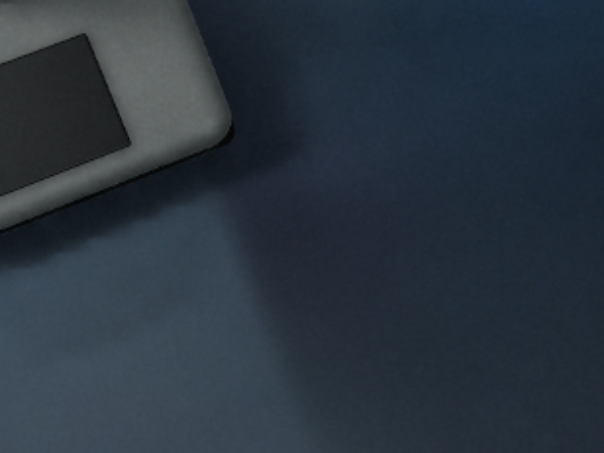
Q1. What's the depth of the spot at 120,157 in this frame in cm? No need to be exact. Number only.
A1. 106

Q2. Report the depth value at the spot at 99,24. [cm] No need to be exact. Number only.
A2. 105

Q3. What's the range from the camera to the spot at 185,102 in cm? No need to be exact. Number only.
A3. 107

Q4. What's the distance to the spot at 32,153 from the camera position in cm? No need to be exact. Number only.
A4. 103

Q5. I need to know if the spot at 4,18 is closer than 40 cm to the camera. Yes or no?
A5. no

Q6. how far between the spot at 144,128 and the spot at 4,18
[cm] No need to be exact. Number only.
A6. 21

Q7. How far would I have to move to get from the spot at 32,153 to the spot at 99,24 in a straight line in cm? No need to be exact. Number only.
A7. 18

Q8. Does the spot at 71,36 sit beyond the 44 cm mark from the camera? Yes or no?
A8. yes

